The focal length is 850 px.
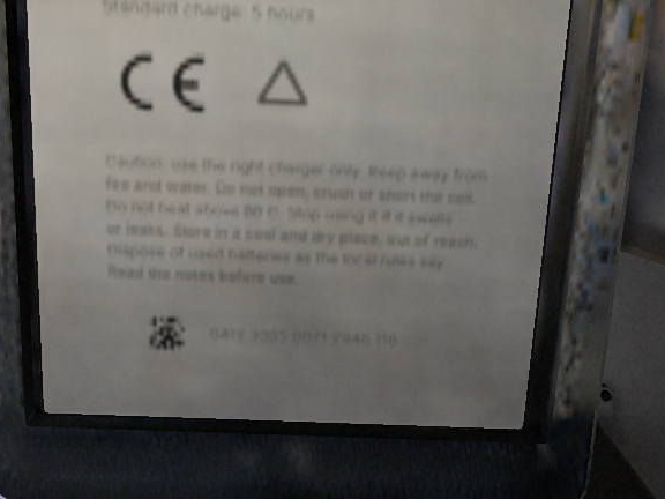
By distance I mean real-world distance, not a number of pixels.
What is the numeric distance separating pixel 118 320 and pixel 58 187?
16 millimetres

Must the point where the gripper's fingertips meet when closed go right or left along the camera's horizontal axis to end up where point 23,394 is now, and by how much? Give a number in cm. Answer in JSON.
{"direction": "left", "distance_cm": 3.3}

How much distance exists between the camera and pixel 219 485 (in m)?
0.10

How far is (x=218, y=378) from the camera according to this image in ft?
0.32

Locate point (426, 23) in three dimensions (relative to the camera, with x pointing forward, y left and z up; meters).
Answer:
(0.089, -0.010, 0.024)

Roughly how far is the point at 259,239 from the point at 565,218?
36 millimetres

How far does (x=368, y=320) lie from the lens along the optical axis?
0.10m

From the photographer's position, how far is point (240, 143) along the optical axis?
0.09m

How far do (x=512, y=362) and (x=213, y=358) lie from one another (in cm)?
3.5

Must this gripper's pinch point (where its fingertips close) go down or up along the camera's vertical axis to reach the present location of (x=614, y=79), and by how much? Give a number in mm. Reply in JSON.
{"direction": "up", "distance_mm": 25}

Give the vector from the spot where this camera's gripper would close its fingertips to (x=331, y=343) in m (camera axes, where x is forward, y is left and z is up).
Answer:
(0.022, -0.003, -0.005)

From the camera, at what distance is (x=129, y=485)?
0.336 ft

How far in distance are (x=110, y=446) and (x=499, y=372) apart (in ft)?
0.15

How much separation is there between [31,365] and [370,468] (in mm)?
43

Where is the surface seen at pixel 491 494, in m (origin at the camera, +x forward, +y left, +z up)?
(0.104, -0.019, -0.030)

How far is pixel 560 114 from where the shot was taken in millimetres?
92

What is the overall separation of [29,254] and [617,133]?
0.07 metres

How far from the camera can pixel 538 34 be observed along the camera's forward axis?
89 millimetres

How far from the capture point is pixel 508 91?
0.298ft

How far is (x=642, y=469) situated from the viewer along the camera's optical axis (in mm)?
877

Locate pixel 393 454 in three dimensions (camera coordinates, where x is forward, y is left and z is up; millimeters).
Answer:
(102, -7, -25)

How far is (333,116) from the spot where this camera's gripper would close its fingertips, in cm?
2.6
